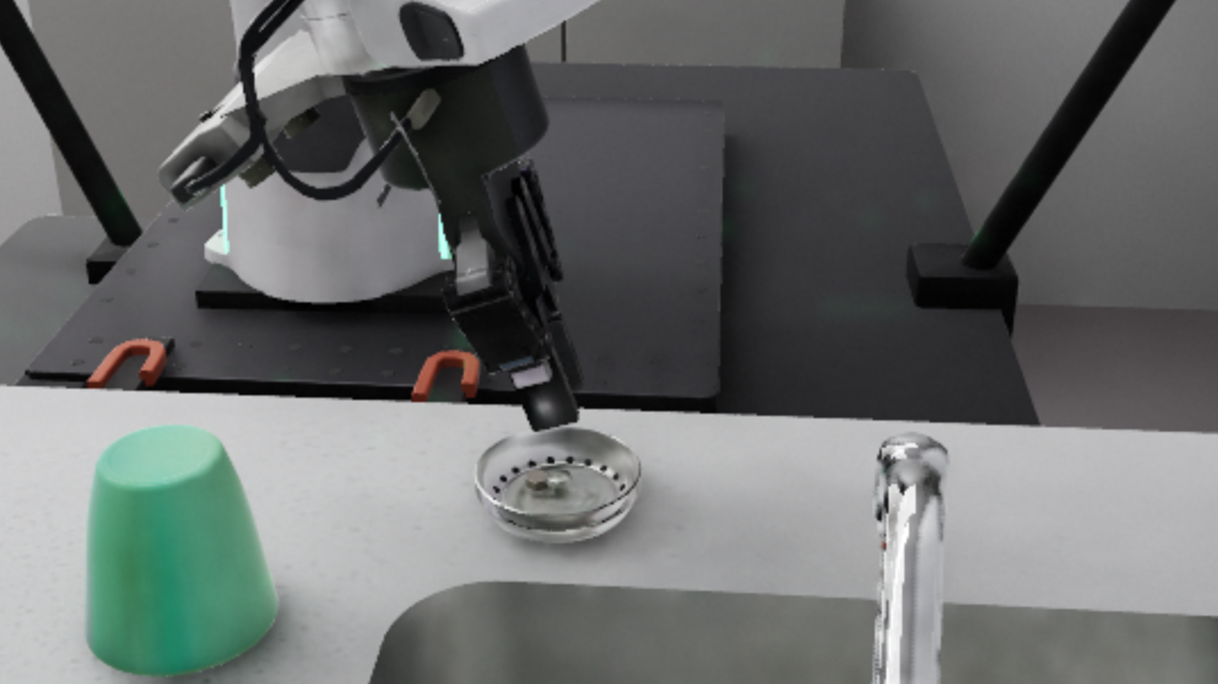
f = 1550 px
Give the true size of the green cup at <148, 571> along its longest axis.
99 mm
For a two-finger grasp, how wide is the green cup at <148, 571>?
70 mm
Report the point-to-point distance between the green cup at <148, 571> and the tap spout at <903, 487>.
297 mm
